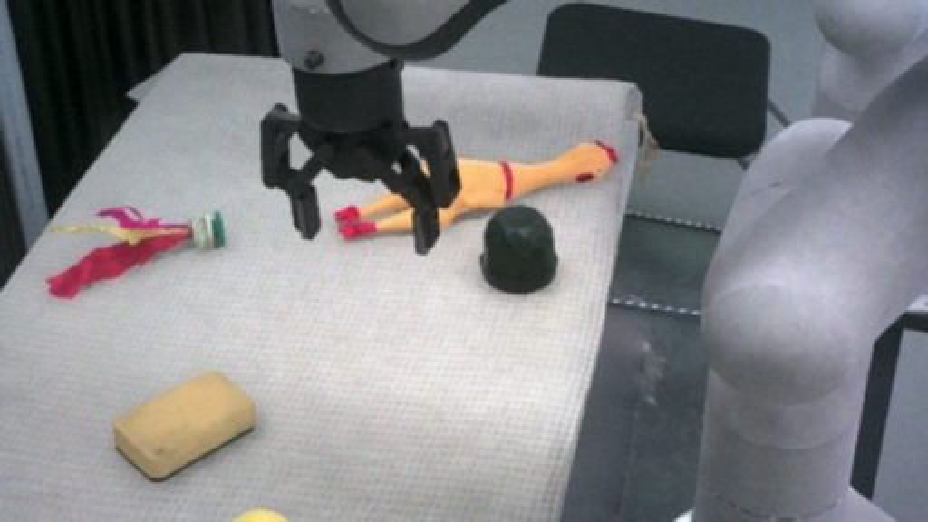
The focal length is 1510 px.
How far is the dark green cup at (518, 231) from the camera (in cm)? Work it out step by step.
Physical span ≈ 8.0 cm
Edge pixels: (518, 205), (518, 280)
Apparent span = 280 - 205 = 75 px
Distance = focal length × physical span / apparent span = 1510 × 8.0 / 75 = 161.1 cm
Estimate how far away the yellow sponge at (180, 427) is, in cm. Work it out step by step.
Physical span ≈ 12.2 cm
Edge pixels: (125, 457), (246, 393)
Apparent span = √((246 - 125)² + (457 - 393)²) = 137 px
Distance = focal length × physical span / apparent span = 1510 × 12.2 / 137 = 134.5 cm
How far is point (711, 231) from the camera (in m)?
2.890
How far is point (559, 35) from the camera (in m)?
2.629
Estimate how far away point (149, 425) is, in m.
1.364
